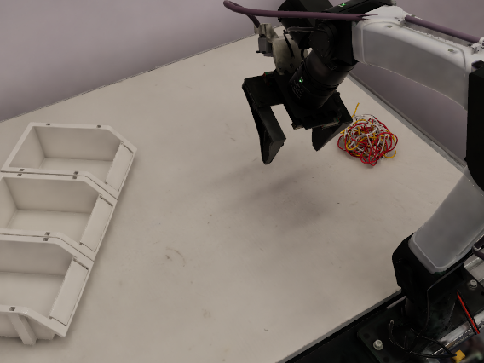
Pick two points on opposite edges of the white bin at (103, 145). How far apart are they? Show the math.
True span ~ 18.8 cm
Edges: (18, 140), (130, 166)
Span in the image = sqrt((130 - 18)**2 + (166 - 140)**2) = 115 px
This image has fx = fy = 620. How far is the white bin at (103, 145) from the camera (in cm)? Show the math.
Depth = focal length * true span / span in the image = 620 * 18.8 / 115 = 101.4 cm
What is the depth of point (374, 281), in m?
0.900
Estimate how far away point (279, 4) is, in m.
1.468
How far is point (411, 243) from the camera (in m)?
0.753
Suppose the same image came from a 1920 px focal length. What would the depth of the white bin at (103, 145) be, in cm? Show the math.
Depth = focal length * true span / span in the image = 1920 * 18.8 / 115 = 313.9 cm
